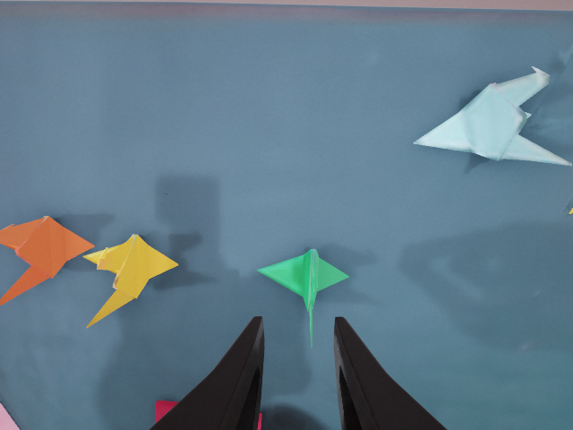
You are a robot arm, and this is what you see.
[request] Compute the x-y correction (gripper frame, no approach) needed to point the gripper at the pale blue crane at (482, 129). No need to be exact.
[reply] 9 centimeters to the right and 6 centimeters up
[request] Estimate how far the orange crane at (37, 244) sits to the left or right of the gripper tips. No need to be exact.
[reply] 14 centimeters to the left
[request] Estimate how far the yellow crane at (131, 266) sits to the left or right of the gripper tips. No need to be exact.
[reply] 9 centimeters to the left
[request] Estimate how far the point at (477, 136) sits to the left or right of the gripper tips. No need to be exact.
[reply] 9 centimeters to the right
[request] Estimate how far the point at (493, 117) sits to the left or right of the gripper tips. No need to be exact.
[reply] 9 centimeters to the right
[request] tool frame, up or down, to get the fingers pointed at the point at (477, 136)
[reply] up
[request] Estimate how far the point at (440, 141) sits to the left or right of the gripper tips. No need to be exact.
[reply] 7 centimeters to the right
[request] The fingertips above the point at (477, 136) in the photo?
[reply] no
